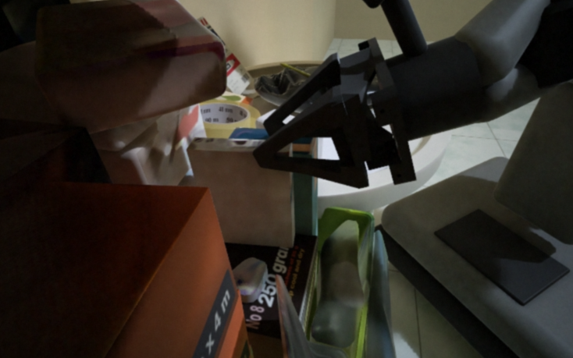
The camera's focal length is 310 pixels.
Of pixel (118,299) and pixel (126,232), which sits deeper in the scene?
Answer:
Pixel (126,232).
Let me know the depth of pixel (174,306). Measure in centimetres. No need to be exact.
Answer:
11 cm.
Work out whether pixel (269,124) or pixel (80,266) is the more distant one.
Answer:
Pixel (269,124).
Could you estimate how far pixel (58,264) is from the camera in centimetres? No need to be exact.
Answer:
10 cm.
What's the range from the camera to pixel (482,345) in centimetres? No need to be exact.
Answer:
61 cm.
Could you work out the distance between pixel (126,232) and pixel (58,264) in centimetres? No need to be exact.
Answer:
2 cm.
